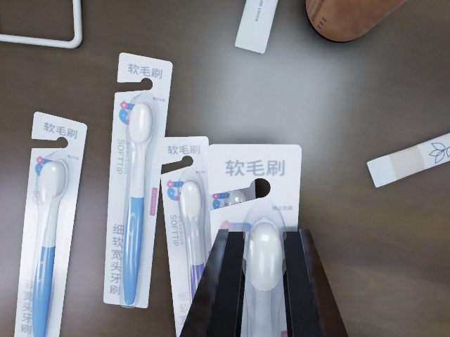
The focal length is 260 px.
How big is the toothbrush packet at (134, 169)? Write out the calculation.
Actual size ~ 21.6 cm
Edge pixels: (120, 305), (146, 56)
Size in pixels = sqrt((146 - 120)**2 + (305 - 56)**2) = 250 px
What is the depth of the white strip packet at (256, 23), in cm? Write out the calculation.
Actual size ~ 2.3 cm
Edge pixels: (241, 19), (271, 27)
Size in pixels = sqrt((271 - 241)**2 + (27 - 19)**2) = 31 px
Distance from the camera = focal length * actual size / size in pixels = 260 * 2.3 / 31 = 19.3 cm
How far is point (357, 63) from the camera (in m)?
0.21
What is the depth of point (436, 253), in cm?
24.2
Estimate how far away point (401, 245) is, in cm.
23.9
